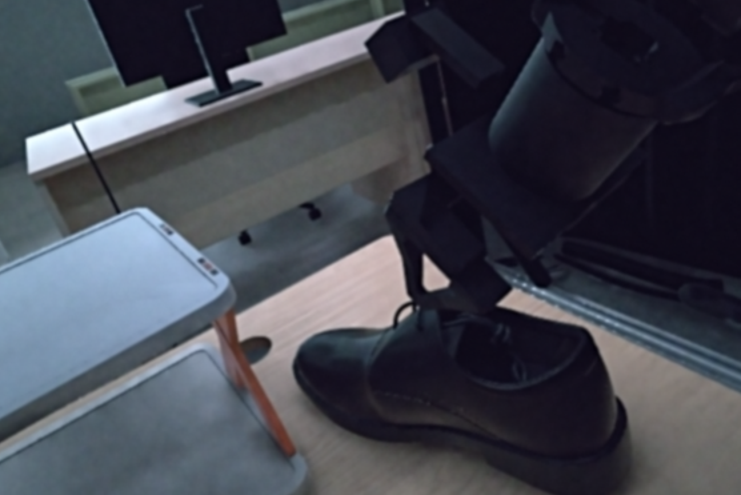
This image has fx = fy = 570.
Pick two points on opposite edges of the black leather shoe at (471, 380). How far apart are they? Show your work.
Physical size ≈ 26.3 cm
Opposite edges: (315, 333), (630, 429)
Size in the image = √((630 − 315)² + (429 − 333)²) = 329 px
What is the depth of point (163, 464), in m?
0.47
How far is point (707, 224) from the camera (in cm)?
151.3
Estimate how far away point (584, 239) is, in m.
1.87
